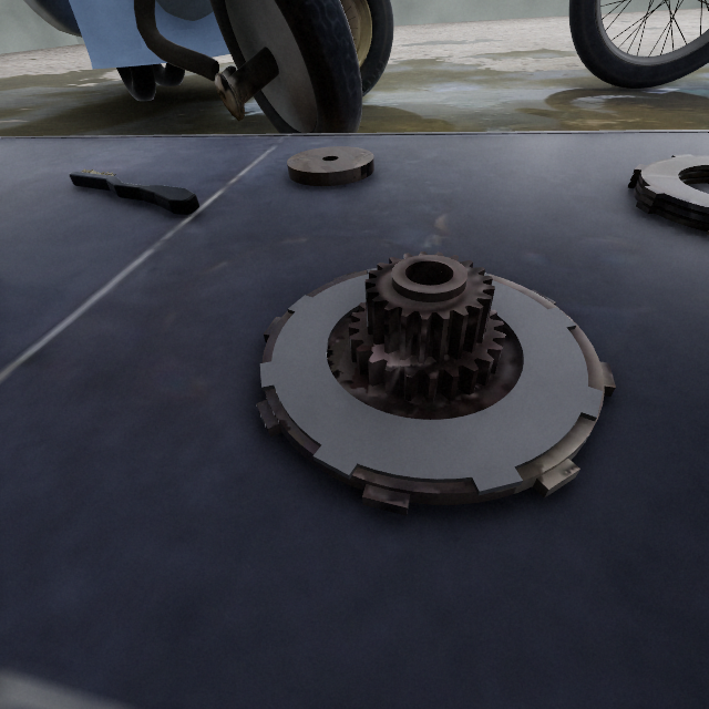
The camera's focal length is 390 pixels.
1. Which sits closer to the camera, the point at x=598, y=302 or the small brown metal disc at x=309, y=172, in this frame?
A. the small brown metal disc at x=309, y=172
B. the point at x=598, y=302
B. the point at x=598, y=302
2. What's the distance to the clutch plate at x=655, y=174 from the camera position?
A. 49.2cm
B. 22.6cm
B. 22.6cm
3. How far does the black handled wire brush at x=170, y=197 lie from the point of view of this shot?
A. 13.9cm
B. 24.5cm
C. 7.9cm
B. 24.5cm
